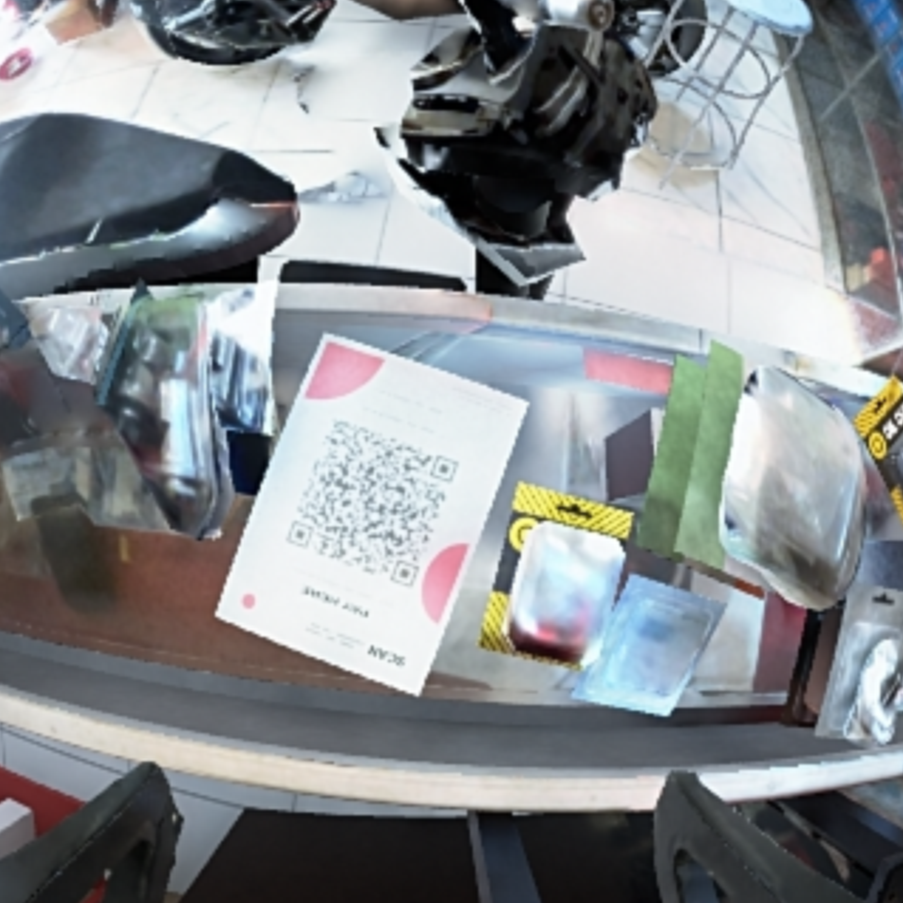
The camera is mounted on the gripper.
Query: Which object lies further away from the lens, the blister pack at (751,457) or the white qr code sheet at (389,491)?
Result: white qr code sheet
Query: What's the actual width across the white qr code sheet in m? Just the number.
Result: 0.157
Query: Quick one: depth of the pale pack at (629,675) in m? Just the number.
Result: 0.365
